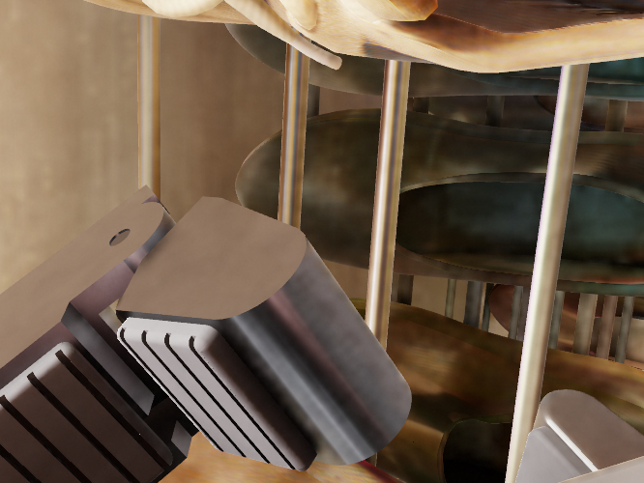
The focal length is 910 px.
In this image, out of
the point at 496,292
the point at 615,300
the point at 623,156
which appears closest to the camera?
the point at 623,156

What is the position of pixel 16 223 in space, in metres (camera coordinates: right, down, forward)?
(-0.121, -0.007, 0.365)

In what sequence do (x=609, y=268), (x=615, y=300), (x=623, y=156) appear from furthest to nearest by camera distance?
(x=615, y=300), (x=609, y=268), (x=623, y=156)

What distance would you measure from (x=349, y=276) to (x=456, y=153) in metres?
0.334

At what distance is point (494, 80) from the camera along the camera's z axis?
36.5 centimetres

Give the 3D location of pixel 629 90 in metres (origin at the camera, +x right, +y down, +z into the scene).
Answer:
(0.118, -0.058, 0.347)

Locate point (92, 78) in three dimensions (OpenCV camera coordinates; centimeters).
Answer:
(-9.8, -7.0, 38.9)

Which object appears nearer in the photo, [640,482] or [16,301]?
[640,482]

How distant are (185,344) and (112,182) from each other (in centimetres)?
34.2

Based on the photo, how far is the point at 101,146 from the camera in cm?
40.4

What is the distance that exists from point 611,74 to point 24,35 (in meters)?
0.246

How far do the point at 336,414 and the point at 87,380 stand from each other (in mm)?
29

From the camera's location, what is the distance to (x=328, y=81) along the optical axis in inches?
16.30

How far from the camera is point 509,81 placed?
1.191ft

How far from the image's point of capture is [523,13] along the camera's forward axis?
9.58 inches

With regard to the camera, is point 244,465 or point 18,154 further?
point 18,154

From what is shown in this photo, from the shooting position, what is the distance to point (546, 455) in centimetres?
16.4

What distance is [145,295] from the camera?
0.097 m

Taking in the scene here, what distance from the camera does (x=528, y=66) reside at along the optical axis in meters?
0.187

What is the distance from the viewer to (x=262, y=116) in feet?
1.769

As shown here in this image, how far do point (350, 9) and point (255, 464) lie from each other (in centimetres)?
18.8

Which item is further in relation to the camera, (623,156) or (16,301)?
(623,156)

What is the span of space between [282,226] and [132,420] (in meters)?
0.031
